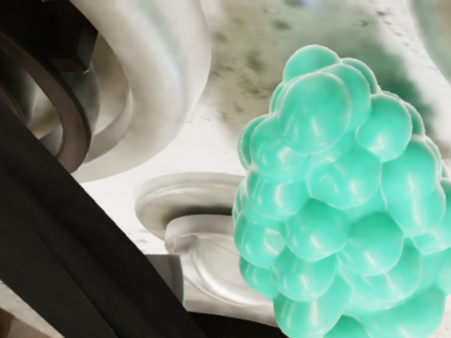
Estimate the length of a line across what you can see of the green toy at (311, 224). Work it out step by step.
Actual span: about 3.8 cm
Edges: (238, 268), (438, 149)
Apparent span = sqrt((438 - 238)^2 + (268 - 149)^2) = 233 px
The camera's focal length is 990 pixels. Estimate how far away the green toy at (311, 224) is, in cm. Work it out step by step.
Distance from the camera = focal length * actual span / apparent span = 990 * 3.8 / 233 = 16.1 cm
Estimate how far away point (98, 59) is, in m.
0.166
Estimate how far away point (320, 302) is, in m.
0.162
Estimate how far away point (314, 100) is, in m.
0.127
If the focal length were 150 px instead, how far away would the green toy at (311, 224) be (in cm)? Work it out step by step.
Distance from the camera = focal length * actual span / apparent span = 150 * 3.8 / 233 = 2.4 cm
